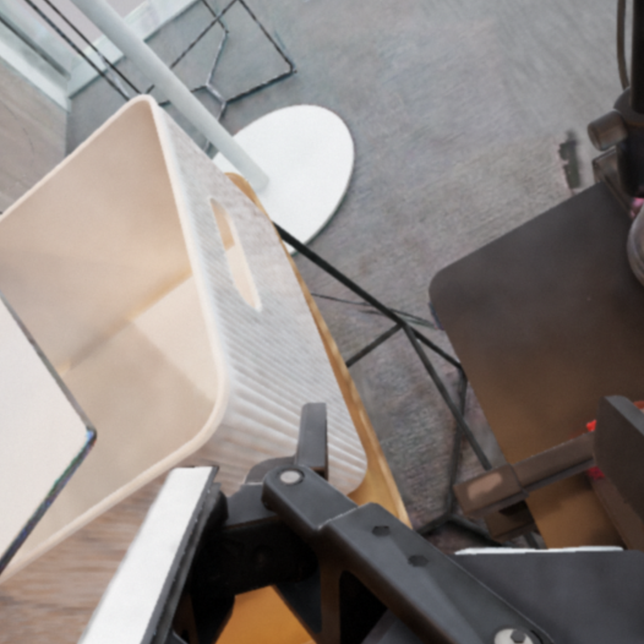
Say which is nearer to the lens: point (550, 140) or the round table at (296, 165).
point (550, 140)

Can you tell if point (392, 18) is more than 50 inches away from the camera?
yep

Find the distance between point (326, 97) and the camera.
1.724 meters

